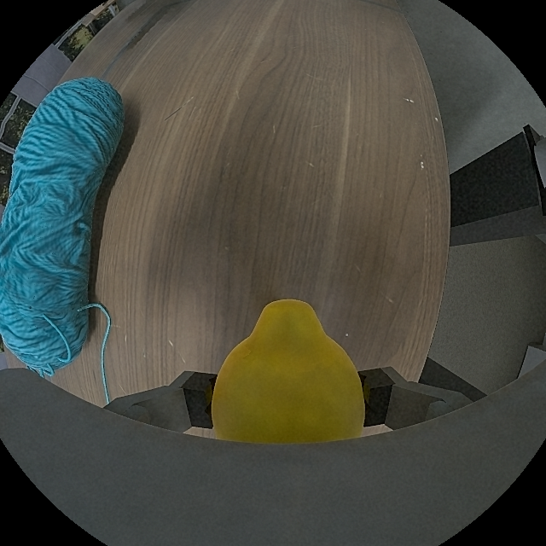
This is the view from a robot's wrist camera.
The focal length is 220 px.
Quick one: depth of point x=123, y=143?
~16.9 centimeters
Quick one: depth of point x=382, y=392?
~6.0 centimeters
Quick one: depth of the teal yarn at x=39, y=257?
~9.9 centimeters
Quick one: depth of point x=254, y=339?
~6.8 centimeters
